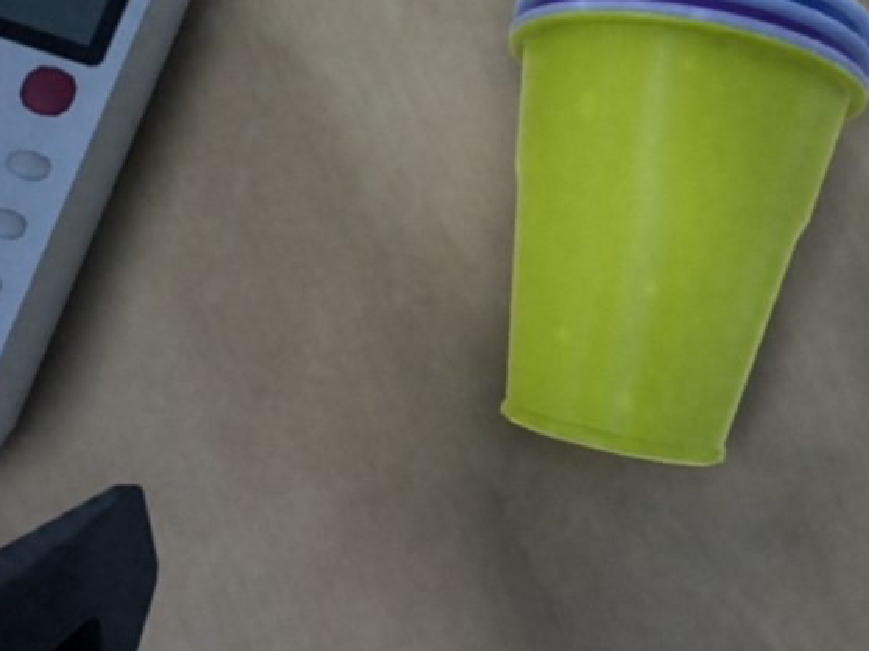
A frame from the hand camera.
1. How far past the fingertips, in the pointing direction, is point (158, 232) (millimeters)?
Roughly 101 mm ahead of the tips.
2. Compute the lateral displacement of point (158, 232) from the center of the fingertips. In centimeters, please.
8.2 cm to the left or so.
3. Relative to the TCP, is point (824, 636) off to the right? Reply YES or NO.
YES
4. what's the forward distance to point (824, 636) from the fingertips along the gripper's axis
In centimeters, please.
Estimated 7.0 cm.
